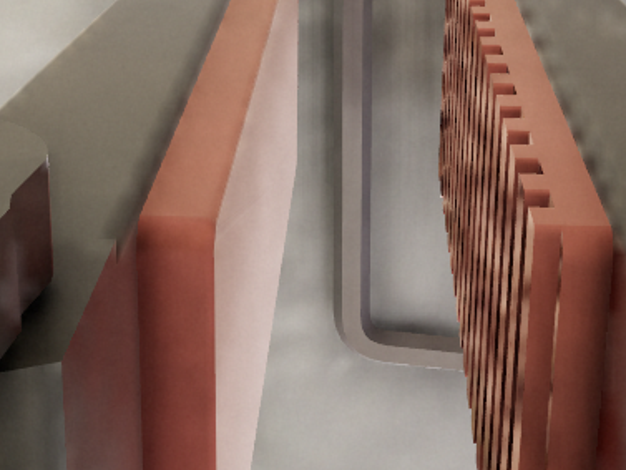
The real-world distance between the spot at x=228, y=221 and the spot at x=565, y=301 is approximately 1.5cm.
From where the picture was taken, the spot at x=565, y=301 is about 5.7cm away.
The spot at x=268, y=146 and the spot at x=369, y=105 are 4.9cm apart.
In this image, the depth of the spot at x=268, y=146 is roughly 8.8cm.
